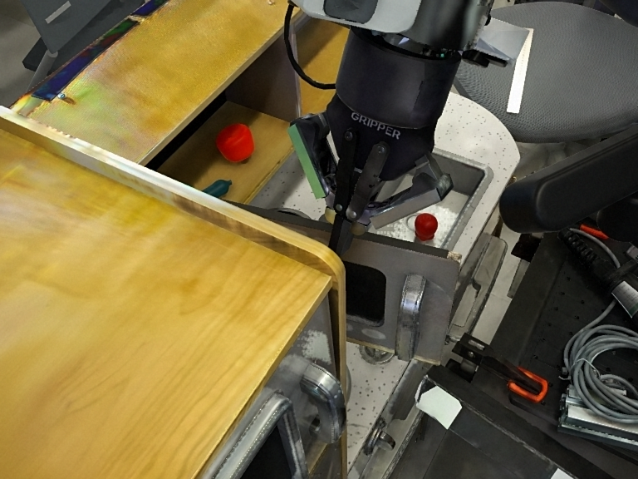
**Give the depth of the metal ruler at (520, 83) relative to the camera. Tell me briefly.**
Roughly 1.437m.

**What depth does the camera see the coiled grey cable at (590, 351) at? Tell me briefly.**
Roughly 0.709m.

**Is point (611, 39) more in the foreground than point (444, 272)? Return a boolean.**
false

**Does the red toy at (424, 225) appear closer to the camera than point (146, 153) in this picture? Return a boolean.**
false

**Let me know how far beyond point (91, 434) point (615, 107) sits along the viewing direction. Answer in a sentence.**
Point (615, 107) is farther by 0.971m.

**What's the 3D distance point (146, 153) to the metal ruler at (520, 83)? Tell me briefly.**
Roughly 1.073m.

